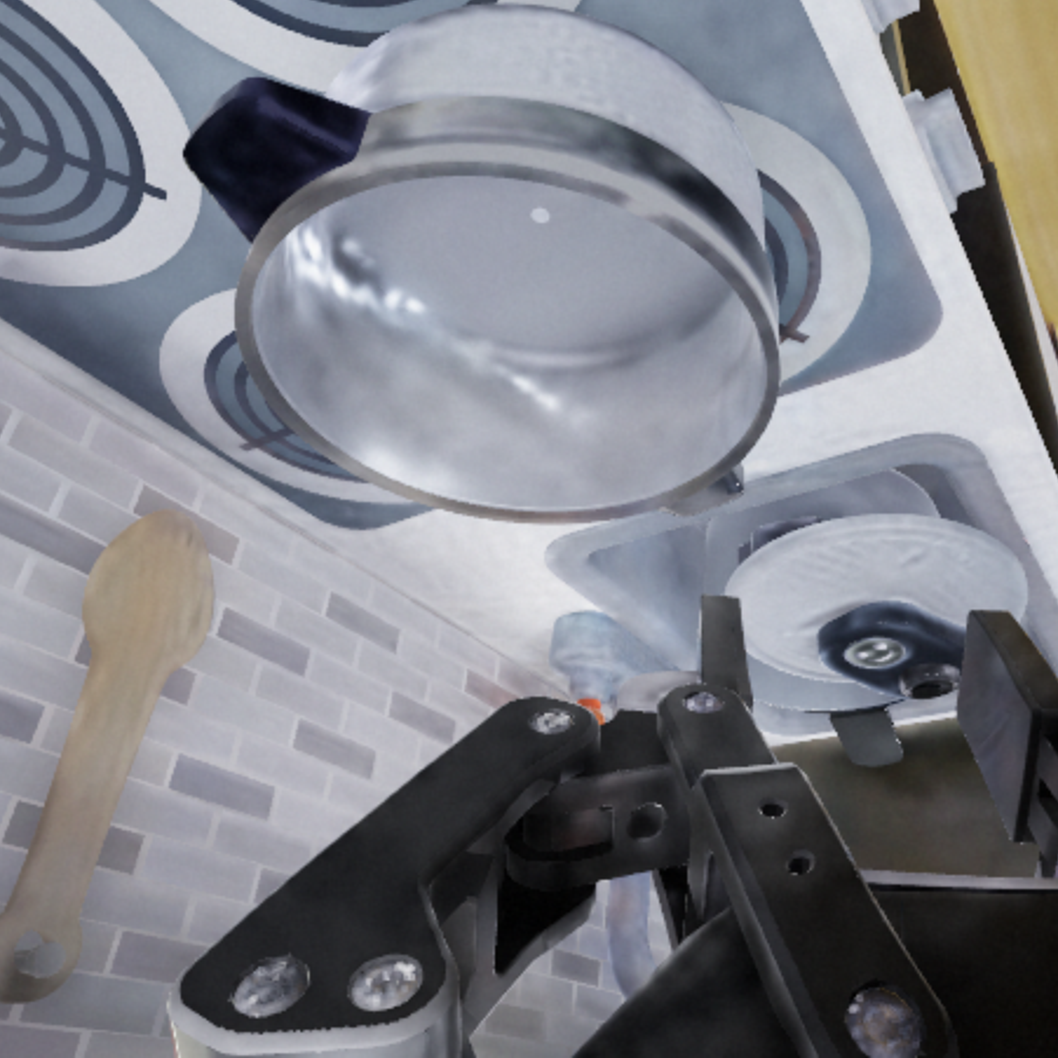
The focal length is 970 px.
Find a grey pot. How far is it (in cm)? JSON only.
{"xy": [491, 301], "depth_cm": 28.4}
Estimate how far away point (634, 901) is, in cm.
43.0
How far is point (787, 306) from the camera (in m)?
0.29
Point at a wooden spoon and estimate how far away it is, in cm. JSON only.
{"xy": [153, 620], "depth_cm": 32.5}
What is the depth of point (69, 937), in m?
0.28
